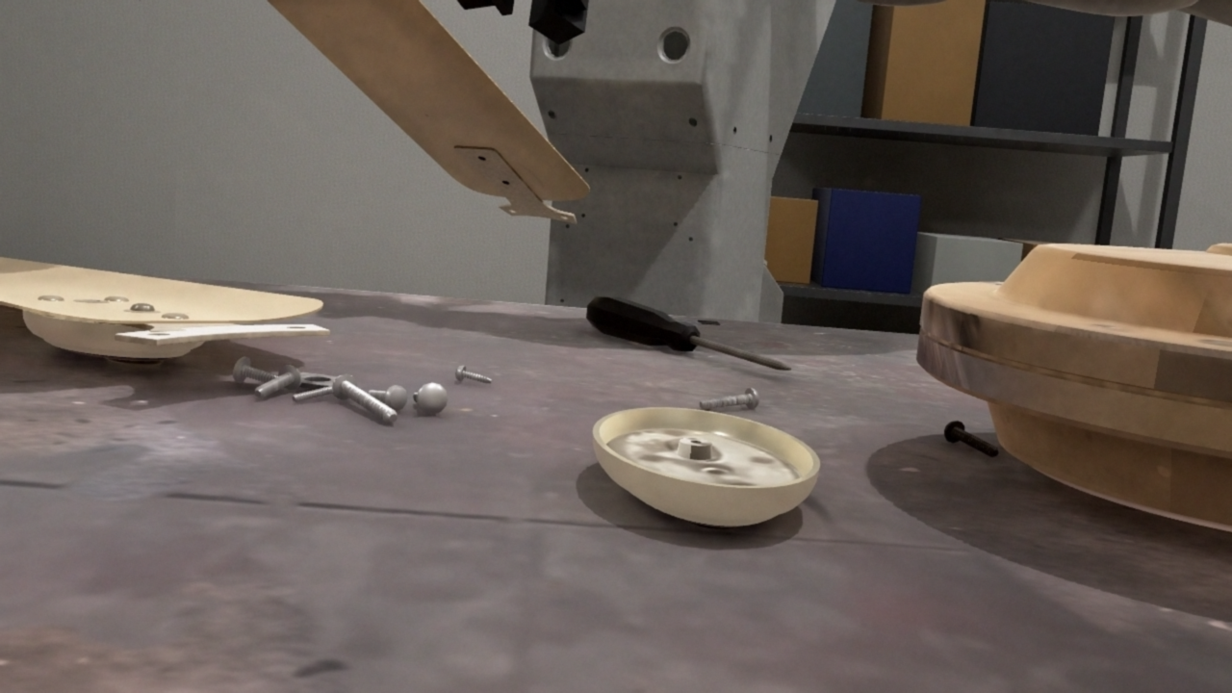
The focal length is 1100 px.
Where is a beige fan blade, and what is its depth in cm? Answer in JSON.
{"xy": [473, 127], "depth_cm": 80.1}
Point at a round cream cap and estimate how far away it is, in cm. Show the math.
Location: (640, 446)
Edges: (594, 446), (811, 490)
Apparent size = √((811 − 594)² + (490 − 446)²) = 221 px
True size ≈ 5.7 cm
Distance from the camera = focal length × true size / apparent size = 1100 × 5.7 / 221 = 28.4 cm
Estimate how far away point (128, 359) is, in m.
0.402
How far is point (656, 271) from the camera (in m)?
1.079
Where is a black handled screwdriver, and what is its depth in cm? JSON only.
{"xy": [601, 315], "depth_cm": 59.4}
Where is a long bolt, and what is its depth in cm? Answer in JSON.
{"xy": [348, 385], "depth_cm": 37.9}
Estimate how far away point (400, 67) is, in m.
0.737
